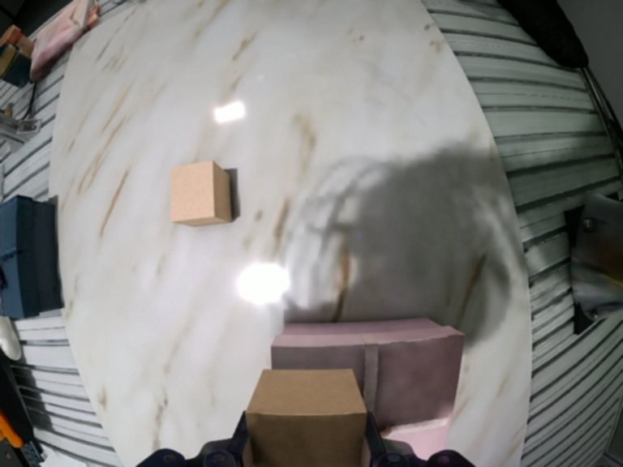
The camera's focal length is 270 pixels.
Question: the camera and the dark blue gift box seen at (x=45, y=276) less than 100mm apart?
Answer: no

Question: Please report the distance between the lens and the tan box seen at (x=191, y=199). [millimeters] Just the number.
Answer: 208

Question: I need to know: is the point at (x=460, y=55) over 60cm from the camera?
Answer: no

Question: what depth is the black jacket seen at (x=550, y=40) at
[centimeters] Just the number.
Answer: 24.8

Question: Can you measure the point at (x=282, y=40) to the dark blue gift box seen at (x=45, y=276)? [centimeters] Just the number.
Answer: 42.7

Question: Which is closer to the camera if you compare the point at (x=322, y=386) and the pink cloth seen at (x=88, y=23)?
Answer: point at (x=322, y=386)

